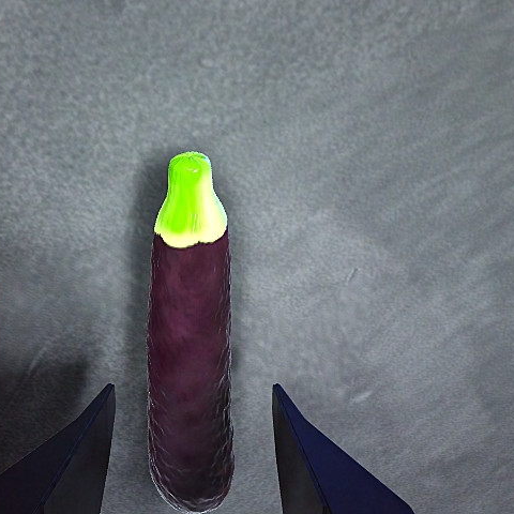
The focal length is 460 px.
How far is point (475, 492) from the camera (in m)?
0.263
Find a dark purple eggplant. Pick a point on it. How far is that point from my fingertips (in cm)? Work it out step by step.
Where the fingertips would meet: pixel (193, 397), depth: about 18.5 cm
Dark purple eggplant: pixel (185, 382), depth: about 17.9 cm
Forward = object depth - fingertip depth = 17.9 - 18.5 = -0.6 cm
Right of the fingertips: about -0.3 cm
Down from the fingertips: about -0.8 cm
Straight-line distance = sqrt(forward^2 + right^2 + down^2) = sqrt((-0.6)^2 + (-0.3)^2 + (-0.8)^2) = 1.0 cm
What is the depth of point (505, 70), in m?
0.159
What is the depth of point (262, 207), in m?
0.182
